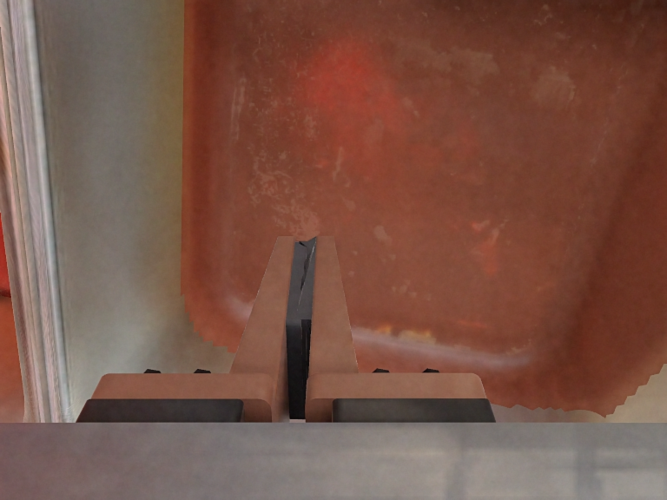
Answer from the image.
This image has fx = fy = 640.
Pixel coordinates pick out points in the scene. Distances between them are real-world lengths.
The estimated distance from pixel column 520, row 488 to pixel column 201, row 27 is 28.4 centimeters.
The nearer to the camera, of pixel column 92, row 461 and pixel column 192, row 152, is pixel column 92, row 461.
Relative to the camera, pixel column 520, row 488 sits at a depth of 7.6 centimeters.
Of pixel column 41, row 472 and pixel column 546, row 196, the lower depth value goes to pixel column 41, row 472.
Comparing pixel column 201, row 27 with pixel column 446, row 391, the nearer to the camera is pixel column 446, row 391.
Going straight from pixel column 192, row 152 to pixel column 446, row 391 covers 26.2 centimeters.
